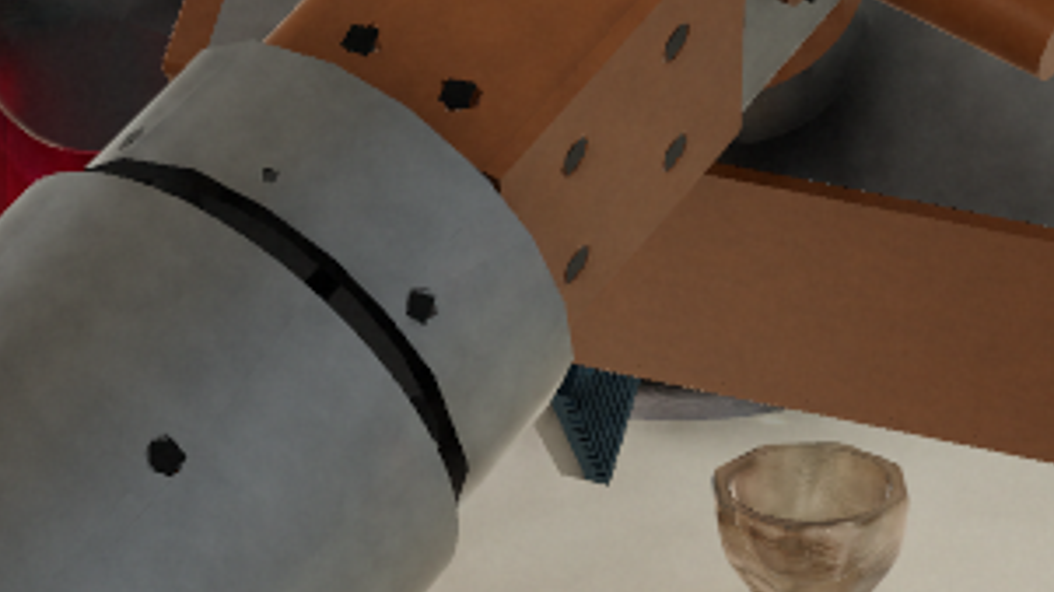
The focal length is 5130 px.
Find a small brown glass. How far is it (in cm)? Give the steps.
Position in the image: (800, 502)
Opposite edges: (725, 556), (895, 556)
Apparent size = 895 - 725 = 170 px
Actual size ≈ 3.0 cm
Distance = focal length × actual size / apparent size = 5130 × 3.0 / 170 = 90.5 cm
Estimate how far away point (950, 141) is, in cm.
68.6
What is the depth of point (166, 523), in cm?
48.0
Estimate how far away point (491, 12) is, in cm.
52.1
